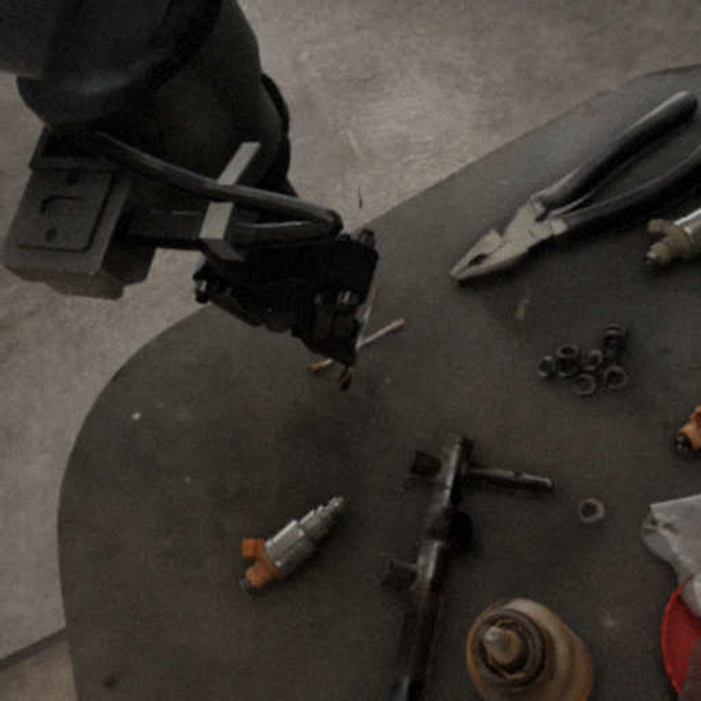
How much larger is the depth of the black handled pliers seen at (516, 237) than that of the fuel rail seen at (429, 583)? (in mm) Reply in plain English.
Subtracting the depth of the fuel rail seen at (429, 583) from that of the black handled pliers seen at (516, 237) gives 84 mm.

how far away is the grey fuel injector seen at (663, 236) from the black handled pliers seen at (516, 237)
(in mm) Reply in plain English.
Taking depth into account, the black handled pliers seen at (516, 237) and the grey fuel injector seen at (663, 236) are 89 mm apart.

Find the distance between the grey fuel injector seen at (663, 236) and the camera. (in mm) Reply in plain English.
From where the picture was taken, the grey fuel injector seen at (663, 236) is about 479 mm away.

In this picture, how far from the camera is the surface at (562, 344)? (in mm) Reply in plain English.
The image puts the surface at (562, 344) at a depth of 484 mm.

